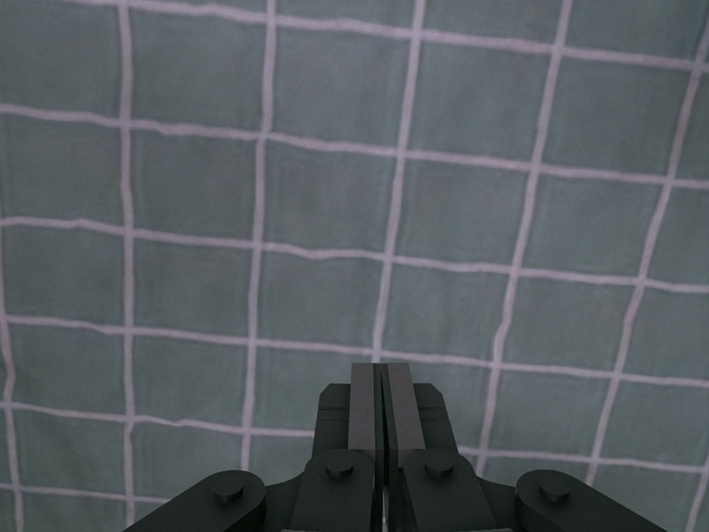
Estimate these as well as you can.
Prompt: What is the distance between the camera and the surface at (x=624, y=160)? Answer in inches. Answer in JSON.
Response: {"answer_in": 8.7}

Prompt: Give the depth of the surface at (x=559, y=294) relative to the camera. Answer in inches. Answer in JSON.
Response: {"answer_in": 9.3}

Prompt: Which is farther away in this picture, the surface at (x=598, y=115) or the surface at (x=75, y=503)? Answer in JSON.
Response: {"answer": "surface at (x=75, y=503)"}

